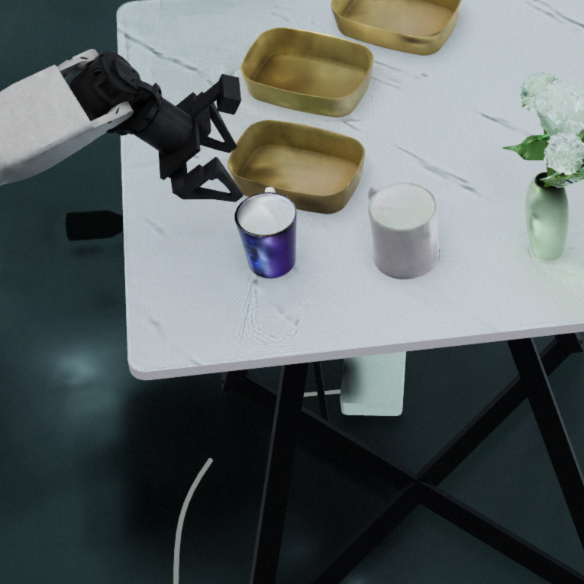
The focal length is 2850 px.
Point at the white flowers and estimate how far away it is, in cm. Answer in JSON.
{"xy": [577, 114], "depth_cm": 340.2}
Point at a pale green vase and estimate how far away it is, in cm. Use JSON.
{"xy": [546, 224], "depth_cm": 355.2}
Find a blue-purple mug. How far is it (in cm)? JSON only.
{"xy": [271, 242], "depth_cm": 355.8}
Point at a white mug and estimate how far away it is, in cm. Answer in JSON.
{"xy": [394, 217], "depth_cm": 363.3}
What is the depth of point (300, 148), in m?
3.775
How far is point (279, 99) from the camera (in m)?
3.826
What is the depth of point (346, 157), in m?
3.753
